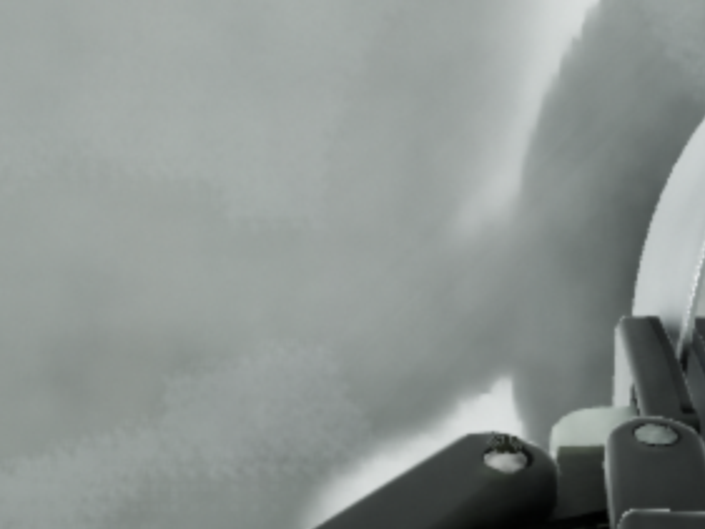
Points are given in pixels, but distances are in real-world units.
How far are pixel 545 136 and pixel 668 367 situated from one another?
54mm

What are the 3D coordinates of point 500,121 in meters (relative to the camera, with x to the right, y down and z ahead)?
(0.025, -0.024, 0.171)

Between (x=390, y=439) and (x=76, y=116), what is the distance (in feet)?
0.251

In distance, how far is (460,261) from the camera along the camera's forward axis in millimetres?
173

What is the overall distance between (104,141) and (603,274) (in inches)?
4.28

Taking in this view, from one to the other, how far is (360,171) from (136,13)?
0.138 ft

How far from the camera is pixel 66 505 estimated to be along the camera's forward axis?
0.449 ft

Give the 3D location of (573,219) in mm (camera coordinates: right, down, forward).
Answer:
(41, -8, 190)

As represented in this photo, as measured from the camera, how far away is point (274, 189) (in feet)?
0.476

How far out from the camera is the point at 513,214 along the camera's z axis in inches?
7.04

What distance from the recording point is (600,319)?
0.668ft

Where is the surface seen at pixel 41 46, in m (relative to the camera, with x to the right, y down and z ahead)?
(-0.035, -0.025, 0.120)

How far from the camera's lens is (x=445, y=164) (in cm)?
16.5

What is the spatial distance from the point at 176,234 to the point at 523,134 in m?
0.067

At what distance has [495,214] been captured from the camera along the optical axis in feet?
0.577

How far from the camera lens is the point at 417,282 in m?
0.168

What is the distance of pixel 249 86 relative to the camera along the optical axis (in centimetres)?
13.8

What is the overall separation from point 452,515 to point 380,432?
6.3cm
